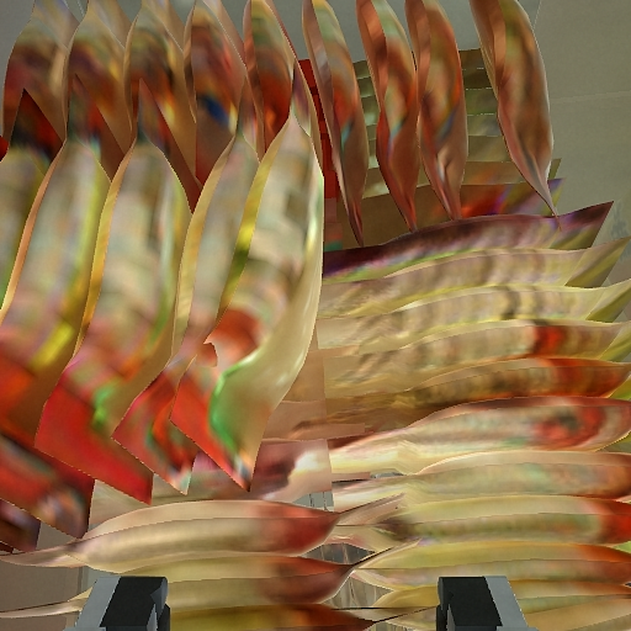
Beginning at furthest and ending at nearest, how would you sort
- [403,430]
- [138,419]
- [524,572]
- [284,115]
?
1. [284,115]
2. [403,430]
3. [524,572]
4. [138,419]

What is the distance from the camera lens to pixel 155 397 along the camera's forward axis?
0.516 ft

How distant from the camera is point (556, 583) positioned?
0.601 ft

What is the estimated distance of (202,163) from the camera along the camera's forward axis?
21.8 centimetres

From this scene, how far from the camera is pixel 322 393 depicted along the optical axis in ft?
0.885

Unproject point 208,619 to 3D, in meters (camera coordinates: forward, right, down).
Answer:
(0.181, -0.030, 0.086)

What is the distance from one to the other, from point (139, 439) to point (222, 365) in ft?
0.091

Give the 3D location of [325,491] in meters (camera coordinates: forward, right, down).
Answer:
(0.269, 0.004, 0.073)

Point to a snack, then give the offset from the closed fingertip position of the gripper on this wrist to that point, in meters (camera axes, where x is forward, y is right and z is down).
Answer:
[279, 265], offset (0.014, -0.006, -0.077)

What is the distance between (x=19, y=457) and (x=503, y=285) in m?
0.175

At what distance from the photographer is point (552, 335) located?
21.7 cm

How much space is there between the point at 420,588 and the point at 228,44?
0.216 metres

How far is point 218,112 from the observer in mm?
234

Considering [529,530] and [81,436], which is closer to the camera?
[81,436]

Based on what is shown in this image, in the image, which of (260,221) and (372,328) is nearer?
(260,221)

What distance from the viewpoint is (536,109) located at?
0.243 m

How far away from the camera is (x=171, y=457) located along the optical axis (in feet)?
0.641

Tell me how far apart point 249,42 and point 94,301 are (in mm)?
130
